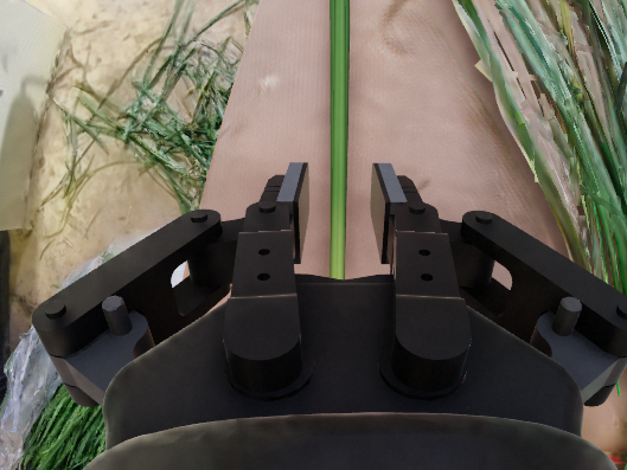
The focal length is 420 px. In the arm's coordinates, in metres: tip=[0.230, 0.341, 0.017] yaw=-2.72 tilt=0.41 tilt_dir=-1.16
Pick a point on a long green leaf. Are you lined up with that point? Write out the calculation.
Long green leaf: pixel (338, 252)
Spot straight below the gripper: (338, 192)
Gap right in the picture: about 0.001 m
Gap up in the picture: about -0.028 m
Picture right, in the arm's axes = (cos(yaw), sin(yaw)) = (cos(-2.72), sin(-2.72)) = (-0.912, -0.409)
Picture up, in the arm's axes = (-sin(yaw), cos(yaw)) = (0.409, -0.912)
Move = gap right * picture right + gap up * picture up = 0.001 * (-0.912, -0.409) + (-0.028) * (0.409, -0.912) = (-0.012, 0.025) m
Goal = tip + move = (0.230, 0.341) + (-0.012, 0.025) = (0.218, 0.366) m
Distance to move = sqrt((-0.012)^2 + 0.025^2) = 0.028 m
Lined up (within 0.02 m)? 0.028 >= 0.02, so no
